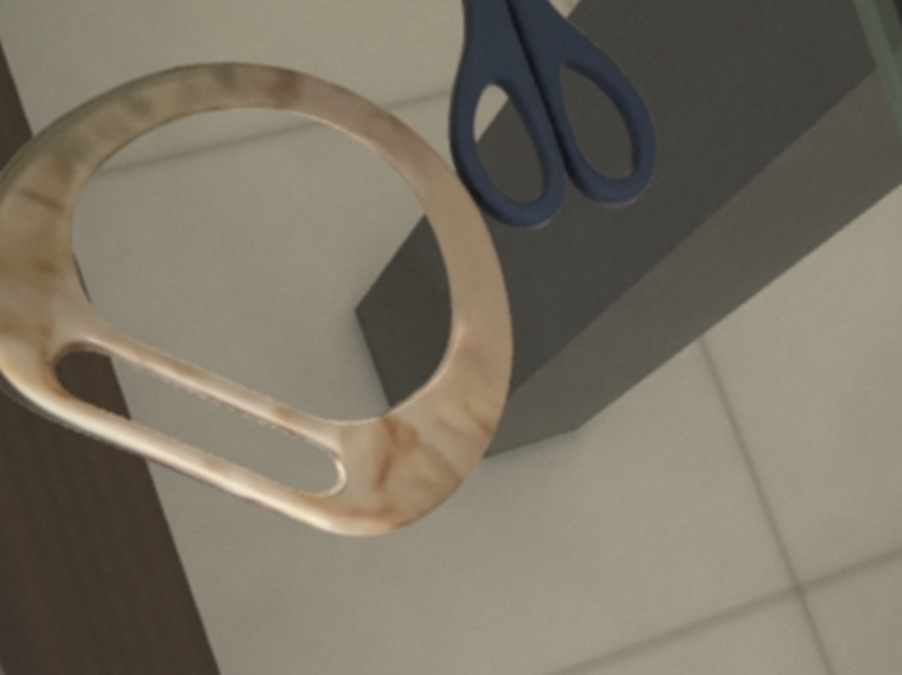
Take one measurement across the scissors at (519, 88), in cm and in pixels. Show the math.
True size ≈ 6.3 cm
Opposite edges: (451, 88), (637, 88)
Size in pixels = 637 - 451 = 186 px
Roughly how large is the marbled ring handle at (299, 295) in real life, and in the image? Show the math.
True size ≈ 16.4 cm
Opposite edges: (1, 171), (508, 383)
Size in pixels = √((508 - 1)² + (383 - 171)²) = 550 px
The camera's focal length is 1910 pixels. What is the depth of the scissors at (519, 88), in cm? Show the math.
Distance from the camera = focal length × true size / size in pixels = 1910 × 6.3 / 186 = 64.7 cm
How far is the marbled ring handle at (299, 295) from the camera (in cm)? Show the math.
Distance from the camera = focal length × true size / size in pixels = 1910 × 16.4 / 550 = 57.0 cm
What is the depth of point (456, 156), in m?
0.61
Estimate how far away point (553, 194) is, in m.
0.61
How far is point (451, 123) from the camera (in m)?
0.61
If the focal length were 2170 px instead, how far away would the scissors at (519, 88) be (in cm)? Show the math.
Distance from the camera = focal length × true size / size in pixels = 2170 × 6.3 / 186 = 73.5 cm
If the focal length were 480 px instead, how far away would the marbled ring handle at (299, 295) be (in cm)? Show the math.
Distance from the camera = focal length × true size / size in pixels = 480 × 16.4 / 550 = 14.3 cm
